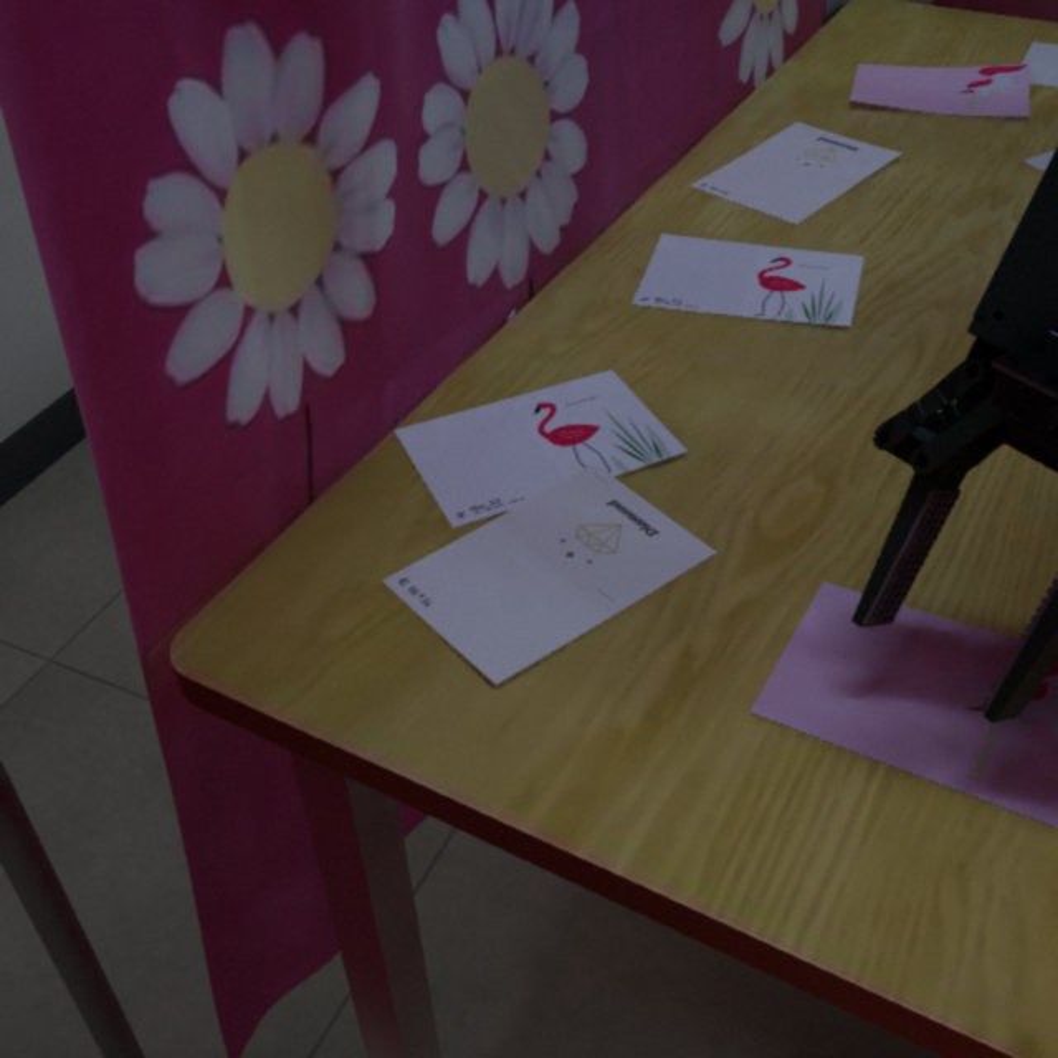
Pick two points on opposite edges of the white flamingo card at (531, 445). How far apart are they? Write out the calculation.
Real size: about 13.8 cm
Edges: (423, 479), (648, 410)
Size in the image = sqrt((648 - 423)^2 + (479 - 410)^2) = 235 px
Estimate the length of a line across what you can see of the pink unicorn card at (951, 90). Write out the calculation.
Real size: about 14.3 cm
Edges: (851, 90), (1029, 90)
Size in the image = 1029 - 851 = 178 px
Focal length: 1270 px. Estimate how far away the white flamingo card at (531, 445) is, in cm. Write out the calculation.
Depth = focal length * real size / size in the image = 1270 * 13.8 / 235 = 74.6 cm
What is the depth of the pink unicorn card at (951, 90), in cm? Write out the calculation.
Depth = focal length * real size / size in the image = 1270 * 14.3 / 178 = 102.0 cm
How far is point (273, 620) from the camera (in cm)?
61.8
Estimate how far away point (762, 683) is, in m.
0.57
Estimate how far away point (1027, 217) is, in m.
0.48
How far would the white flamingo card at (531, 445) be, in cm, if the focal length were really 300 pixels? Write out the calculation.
Depth = focal length * real size / size in the image = 300 * 13.8 / 235 = 17.6 cm
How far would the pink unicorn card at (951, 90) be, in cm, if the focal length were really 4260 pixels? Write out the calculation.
Depth = focal length * real size / size in the image = 4260 * 14.3 / 178 = 342.2 cm
